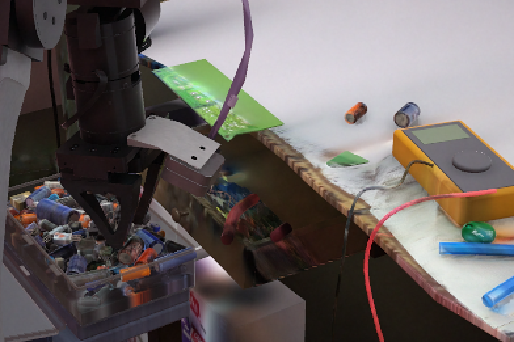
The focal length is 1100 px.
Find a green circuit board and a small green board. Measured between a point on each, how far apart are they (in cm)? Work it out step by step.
Green circuit board: at (206, 83), depth ≈ 115.0 cm
Small green board: at (336, 161), depth ≈ 99.9 cm
Gap across the image ≈ 15.2 cm
Depth gap = 115.0 − 99.9 = 15.1 cm
Straight-line distance = √(gap across the image² + depth gap²) = √(15.2² + 15.1²) = 21.4 cm
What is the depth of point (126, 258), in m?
0.986
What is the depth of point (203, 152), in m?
0.923
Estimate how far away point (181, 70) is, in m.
1.180
